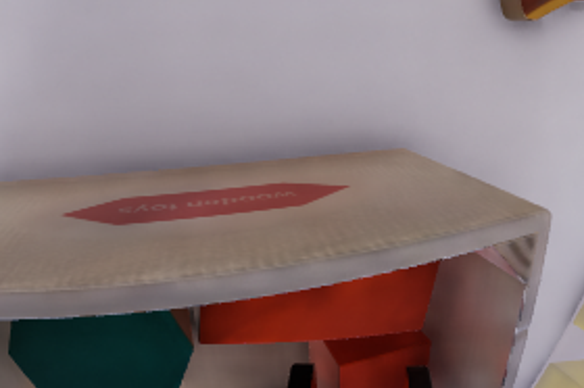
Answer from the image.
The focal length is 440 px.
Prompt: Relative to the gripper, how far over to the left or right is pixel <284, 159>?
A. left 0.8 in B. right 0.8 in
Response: A

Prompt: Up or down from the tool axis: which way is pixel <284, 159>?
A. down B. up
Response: B

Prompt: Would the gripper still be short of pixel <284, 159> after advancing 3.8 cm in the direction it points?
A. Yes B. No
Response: B

